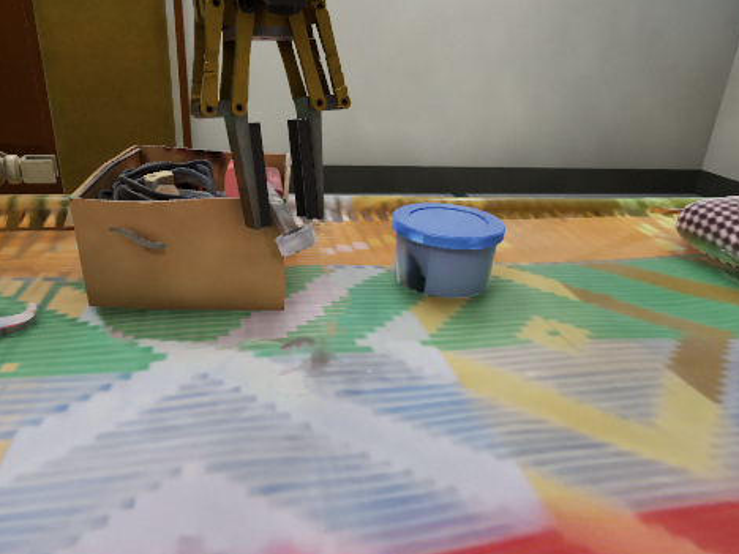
How far away does the blue lidded container at (x=449, y=277) sit from the point where this was shot? Roughly is fine.
~47 cm.
depth from camera for the silver ring spanner at (x=296, y=234)
Roughly is fine.
~36 cm.
What depth does the camera see pixel (x=463, y=392) at? Roughly is fine.
~36 cm.
Looking at this photo, what's the depth of pixel (x=706, y=480)? Roughly is fine.
~30 cm.
Distance of pixel (x=455, y=247) from the lens? Roughly is fine.
~46 cm.
What is the distance between the camera and pixel (x=482, y=456)? Roughly is fine.
~30 cm.
How much larger is the depth of pixel (x=266, y=106) than that of pixel (x=682, y=349)? Roughly is fine.
~181 cm.
